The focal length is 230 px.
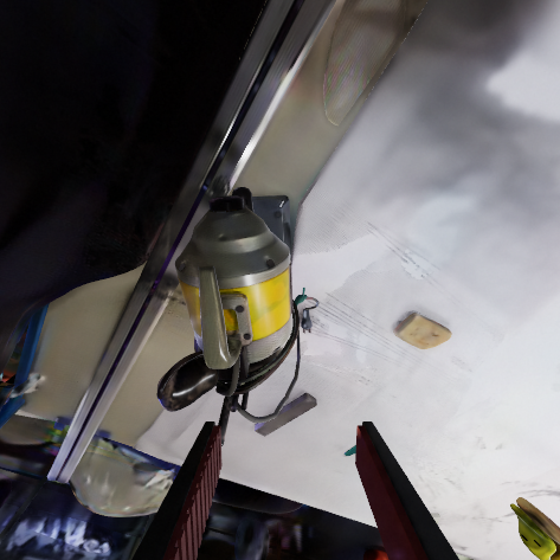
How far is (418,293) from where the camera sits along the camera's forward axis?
1.758 ft

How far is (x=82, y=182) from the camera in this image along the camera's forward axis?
1.405ft

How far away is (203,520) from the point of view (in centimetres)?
8.3

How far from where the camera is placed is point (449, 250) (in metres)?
0.488

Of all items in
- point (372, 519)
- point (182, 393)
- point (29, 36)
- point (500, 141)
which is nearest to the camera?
point (182, 393)

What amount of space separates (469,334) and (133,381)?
939mm

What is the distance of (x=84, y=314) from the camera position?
1.885ft

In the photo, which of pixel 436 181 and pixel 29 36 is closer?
pixel 29 36

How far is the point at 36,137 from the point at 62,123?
45 millimetres

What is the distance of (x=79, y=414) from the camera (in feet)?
2.453

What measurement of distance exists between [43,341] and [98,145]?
55.1 centimetres

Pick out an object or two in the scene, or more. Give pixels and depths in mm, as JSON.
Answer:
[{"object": "black rounded lobe", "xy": [197, 378], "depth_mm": 188}, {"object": "aluminium rail", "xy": [265, 81], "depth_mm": 360}, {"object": "dark grey bar", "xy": [306, 403], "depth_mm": 688}, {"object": "tan block", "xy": [431, 334], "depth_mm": 569}]

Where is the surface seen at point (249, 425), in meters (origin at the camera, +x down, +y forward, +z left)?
(0.490, 0.776, 0.103)

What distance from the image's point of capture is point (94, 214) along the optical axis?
1.512ft

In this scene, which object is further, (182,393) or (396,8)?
(396,8)

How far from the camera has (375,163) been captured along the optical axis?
1.363 ft

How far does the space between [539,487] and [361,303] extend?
127.4 cm

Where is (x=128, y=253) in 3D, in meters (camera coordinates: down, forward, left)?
(-0.056, 0.498, 0.325)
